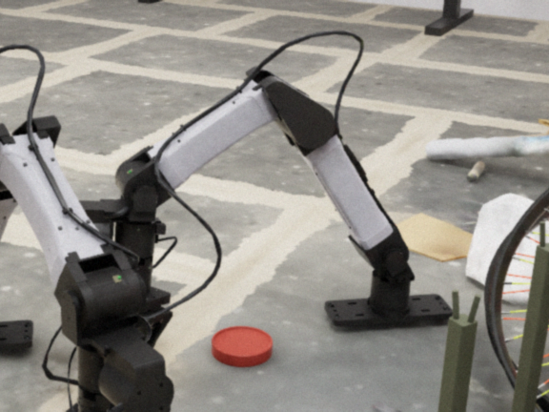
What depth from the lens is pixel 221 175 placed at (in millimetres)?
2148

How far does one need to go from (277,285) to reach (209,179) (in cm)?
55.8

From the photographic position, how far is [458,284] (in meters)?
1.655

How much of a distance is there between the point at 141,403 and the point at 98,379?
0.197 ft

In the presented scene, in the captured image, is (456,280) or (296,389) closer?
(296,389)

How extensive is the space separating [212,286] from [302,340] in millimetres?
234

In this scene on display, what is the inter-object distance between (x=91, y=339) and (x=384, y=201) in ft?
3.793

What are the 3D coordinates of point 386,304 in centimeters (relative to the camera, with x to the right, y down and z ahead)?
(17.7, 15.6, 147.6)

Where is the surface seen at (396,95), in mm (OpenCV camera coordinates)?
(382, -344, 2916)

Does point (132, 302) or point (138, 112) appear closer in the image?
point (132, 302)

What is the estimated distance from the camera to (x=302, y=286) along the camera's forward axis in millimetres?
1622

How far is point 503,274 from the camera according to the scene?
130.9 centimetres

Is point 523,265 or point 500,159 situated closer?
point 523,265

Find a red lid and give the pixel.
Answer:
[250,346]

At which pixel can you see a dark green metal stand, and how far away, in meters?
(533,361), 0.972 meters

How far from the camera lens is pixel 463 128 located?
2600 millimetres

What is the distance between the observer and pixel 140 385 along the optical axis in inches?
36.65

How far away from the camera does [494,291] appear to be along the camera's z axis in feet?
4.213

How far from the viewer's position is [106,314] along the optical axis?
0.965m

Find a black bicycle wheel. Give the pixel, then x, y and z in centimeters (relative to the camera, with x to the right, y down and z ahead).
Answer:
(532, 212), at (37.4, 0.9, 135.9)
